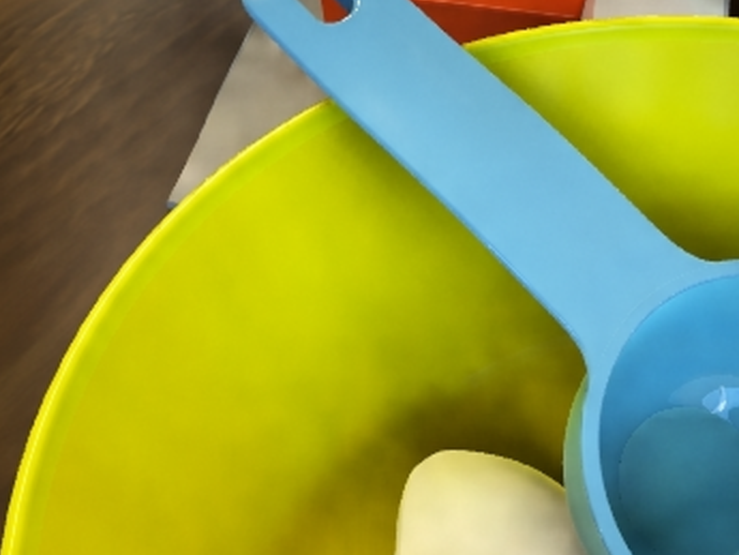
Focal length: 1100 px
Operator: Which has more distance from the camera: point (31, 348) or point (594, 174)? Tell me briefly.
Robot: I think point (31, 348).
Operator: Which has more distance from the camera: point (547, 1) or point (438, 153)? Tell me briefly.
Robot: I think point (547, 1).
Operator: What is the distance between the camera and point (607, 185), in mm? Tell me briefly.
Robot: 169 mm, roughly.
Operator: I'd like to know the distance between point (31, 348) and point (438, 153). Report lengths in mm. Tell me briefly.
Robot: My estimate is 113 mm.
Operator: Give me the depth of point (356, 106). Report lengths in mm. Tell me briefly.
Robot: Around 174 mm.
